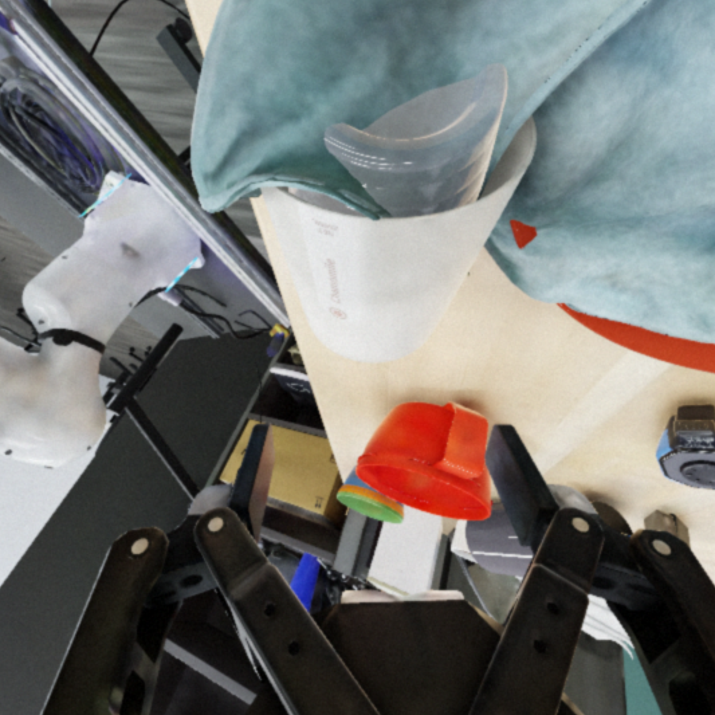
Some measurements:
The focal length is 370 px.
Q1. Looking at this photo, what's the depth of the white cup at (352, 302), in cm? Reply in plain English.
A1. It's roughly 14.6 centimetres from the lens.

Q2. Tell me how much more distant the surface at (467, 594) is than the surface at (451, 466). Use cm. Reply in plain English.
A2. About 73.6 centimetres.

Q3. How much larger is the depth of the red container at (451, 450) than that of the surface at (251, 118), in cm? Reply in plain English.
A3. The gap is 22.1 centimetres.

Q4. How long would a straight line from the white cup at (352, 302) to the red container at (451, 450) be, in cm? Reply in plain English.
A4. 20.9 centimetres or so.

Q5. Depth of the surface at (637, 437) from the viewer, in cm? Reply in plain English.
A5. Roughly 31.5 centimetres from the viewpoint.

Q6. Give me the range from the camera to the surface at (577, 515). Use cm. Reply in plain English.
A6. Close to 10.7 centimetres.

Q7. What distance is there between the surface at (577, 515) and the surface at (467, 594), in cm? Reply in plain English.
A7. Roughly 114.8 centimetres.

